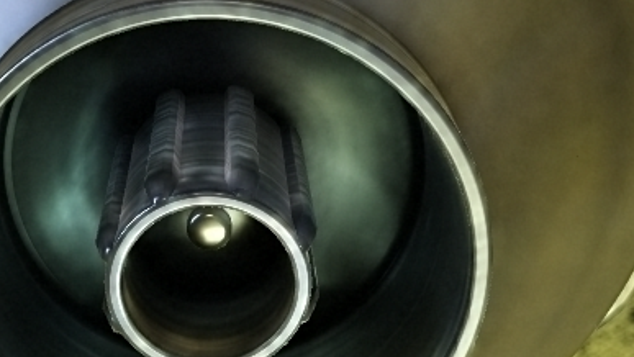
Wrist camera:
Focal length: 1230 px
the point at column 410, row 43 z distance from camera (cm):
12.4
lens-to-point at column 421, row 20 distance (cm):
12.5
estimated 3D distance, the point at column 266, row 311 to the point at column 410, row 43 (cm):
3.1
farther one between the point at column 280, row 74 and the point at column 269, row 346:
point at column 280, row 74
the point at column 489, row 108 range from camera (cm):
13.1
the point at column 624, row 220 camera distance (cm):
16.1
